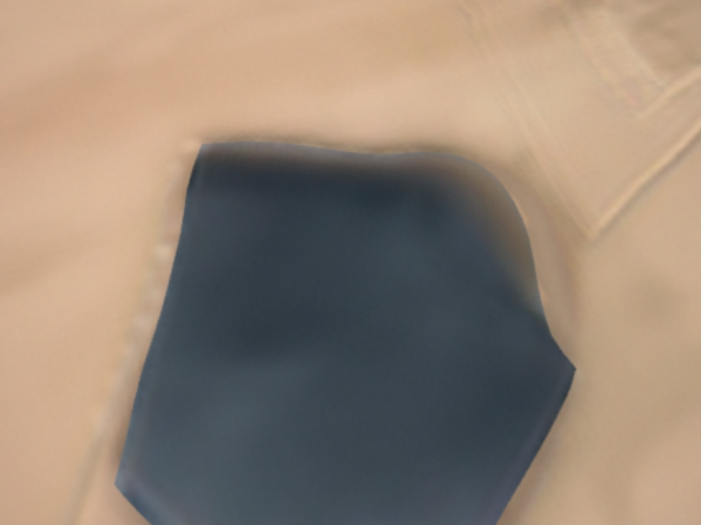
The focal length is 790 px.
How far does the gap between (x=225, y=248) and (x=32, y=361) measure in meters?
0.039

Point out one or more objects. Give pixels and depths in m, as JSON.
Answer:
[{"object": "dark slate-blue scrap", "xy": [295, 363], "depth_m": 0.134}]

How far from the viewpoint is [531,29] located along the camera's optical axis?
0.592ft

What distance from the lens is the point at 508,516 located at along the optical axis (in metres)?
0.133

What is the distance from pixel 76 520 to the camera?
12.5 centimetres

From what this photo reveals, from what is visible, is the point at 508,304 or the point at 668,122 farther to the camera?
the point at 668,122

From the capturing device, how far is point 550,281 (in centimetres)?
15.3

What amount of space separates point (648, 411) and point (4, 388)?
0.371ft

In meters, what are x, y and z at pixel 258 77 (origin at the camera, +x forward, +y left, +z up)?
(0.166, 0.019, 0.039)

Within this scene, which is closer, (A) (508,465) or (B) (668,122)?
(A) (508,465)

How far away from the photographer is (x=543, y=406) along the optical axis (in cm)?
13.5

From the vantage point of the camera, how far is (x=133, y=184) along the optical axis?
15.1cm

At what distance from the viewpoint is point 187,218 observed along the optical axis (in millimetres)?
147

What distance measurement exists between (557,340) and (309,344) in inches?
1.86

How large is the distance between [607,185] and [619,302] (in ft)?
0.086

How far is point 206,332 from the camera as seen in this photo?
13.9 cm

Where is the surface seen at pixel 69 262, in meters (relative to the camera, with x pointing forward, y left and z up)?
(0.143, 0.051, 0.000)
